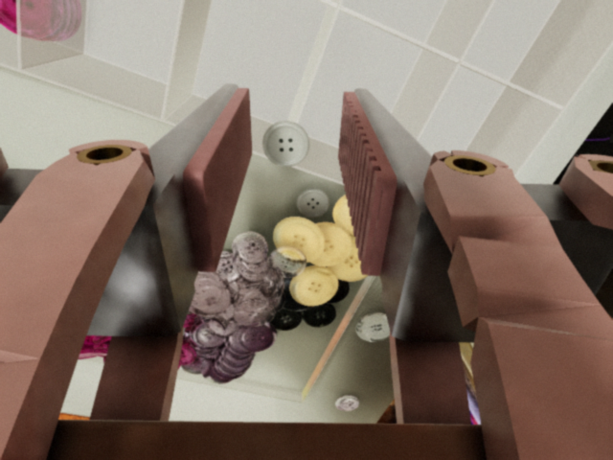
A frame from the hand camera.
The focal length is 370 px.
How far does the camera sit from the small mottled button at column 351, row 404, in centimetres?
30.5
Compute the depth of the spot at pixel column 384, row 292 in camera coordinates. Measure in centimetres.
6.2
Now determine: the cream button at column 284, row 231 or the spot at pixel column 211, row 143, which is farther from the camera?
cream button at column 284, row 231
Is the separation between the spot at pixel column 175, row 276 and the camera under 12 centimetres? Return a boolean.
true
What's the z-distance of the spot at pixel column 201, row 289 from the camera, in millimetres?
218
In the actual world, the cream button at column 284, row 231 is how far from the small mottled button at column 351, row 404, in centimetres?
18.3
